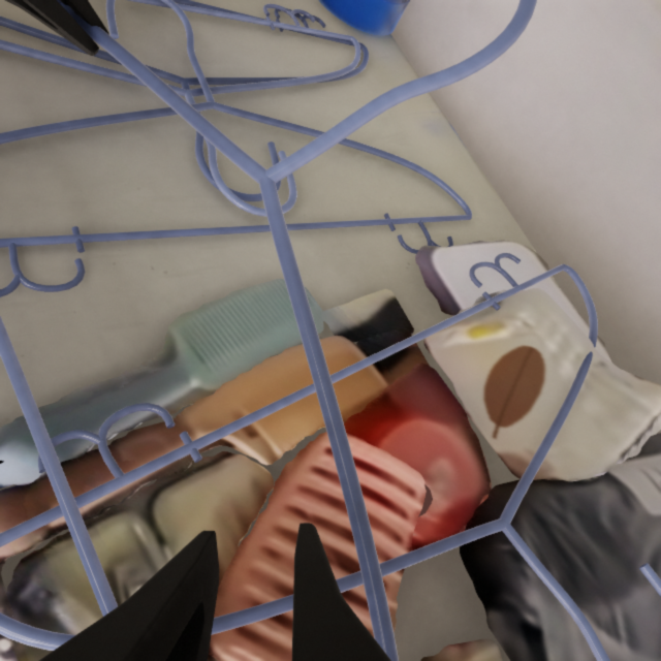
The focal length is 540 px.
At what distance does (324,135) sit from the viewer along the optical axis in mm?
185

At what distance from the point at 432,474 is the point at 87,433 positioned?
0.177 meters

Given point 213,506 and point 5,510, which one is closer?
point 5,510

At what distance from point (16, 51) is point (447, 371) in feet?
1.139

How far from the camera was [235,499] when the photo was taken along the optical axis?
0.841 ft

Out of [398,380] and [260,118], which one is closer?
[398,380]

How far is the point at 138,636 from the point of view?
79mm

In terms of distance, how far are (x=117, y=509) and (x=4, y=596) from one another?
48 millimetres

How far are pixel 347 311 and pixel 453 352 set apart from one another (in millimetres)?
75

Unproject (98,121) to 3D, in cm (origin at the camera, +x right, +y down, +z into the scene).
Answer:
(-14.7, -13.2, 34.2)

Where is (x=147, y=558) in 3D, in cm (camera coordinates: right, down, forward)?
(-7.7, 9.6, 22.7)

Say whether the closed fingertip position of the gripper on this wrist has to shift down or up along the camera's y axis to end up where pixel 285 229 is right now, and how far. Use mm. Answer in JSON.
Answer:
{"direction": "up", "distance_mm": 84}

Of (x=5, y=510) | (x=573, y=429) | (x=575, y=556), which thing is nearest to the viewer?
(x=5, y=510)

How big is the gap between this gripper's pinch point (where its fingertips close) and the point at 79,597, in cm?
13.1

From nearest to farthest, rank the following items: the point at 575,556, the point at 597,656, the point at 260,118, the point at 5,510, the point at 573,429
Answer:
the point at 5,510, the point at 597,656, the point at 575,556, the point at 573,429, the point at 260,118

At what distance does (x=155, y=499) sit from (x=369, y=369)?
0.466ft

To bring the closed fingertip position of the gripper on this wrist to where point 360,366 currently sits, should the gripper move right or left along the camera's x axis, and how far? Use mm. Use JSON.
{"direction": "right", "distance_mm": 34}

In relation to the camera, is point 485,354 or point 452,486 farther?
point 485,354

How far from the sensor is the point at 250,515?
255 mm

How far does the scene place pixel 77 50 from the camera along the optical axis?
0.382m

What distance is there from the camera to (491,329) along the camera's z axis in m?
0.365

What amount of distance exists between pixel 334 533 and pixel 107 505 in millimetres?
101

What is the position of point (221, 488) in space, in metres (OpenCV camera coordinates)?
(-0.052, 0.075, 0.256)

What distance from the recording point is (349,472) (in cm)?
15.8

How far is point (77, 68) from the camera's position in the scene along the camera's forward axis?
366mm

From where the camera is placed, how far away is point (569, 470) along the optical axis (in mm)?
327

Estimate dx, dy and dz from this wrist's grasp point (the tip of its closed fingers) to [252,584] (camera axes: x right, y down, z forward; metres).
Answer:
(-0.017, 0.057, 0.104)
